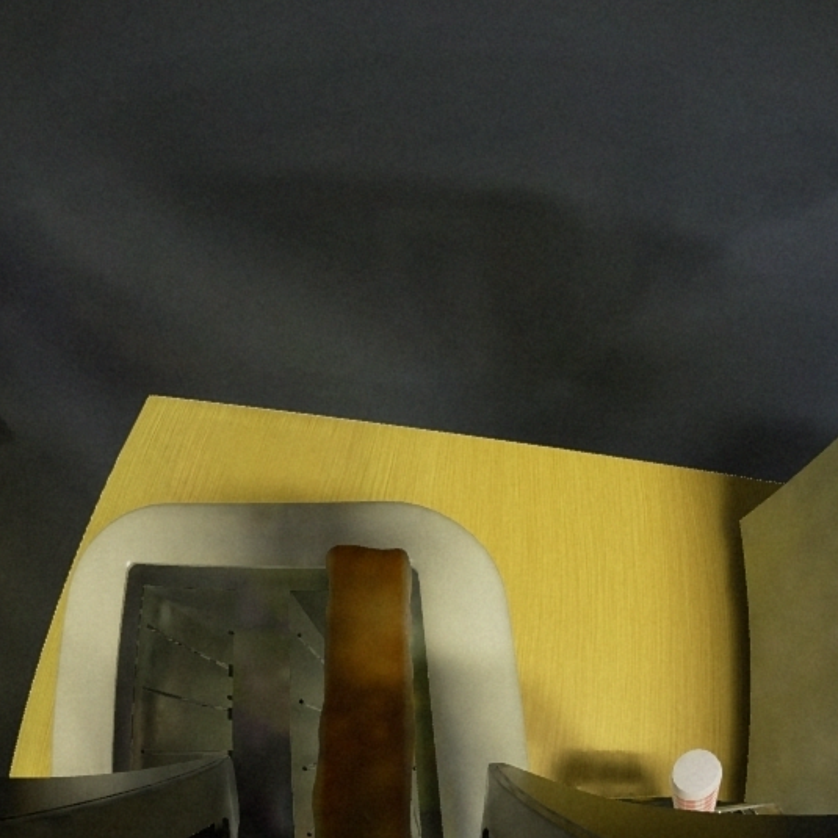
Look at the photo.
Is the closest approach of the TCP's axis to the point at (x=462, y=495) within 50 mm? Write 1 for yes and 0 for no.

0

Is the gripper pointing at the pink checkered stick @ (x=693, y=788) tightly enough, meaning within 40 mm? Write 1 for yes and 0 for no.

0

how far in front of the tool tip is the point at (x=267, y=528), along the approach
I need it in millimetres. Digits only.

58

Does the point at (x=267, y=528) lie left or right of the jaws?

left

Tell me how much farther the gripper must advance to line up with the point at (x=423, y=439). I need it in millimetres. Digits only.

269

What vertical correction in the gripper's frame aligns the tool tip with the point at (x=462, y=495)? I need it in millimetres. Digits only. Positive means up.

50

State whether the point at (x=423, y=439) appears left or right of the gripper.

right

